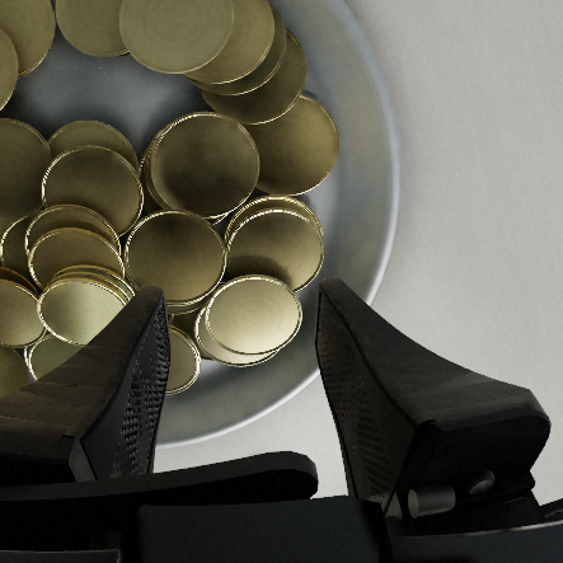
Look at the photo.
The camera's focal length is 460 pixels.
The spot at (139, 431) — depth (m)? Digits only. 0.089
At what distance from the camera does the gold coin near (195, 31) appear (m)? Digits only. 0.115
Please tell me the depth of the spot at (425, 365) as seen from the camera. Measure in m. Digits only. 0.079
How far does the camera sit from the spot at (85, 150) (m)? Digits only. 0.124
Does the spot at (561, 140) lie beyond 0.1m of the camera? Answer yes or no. Yes
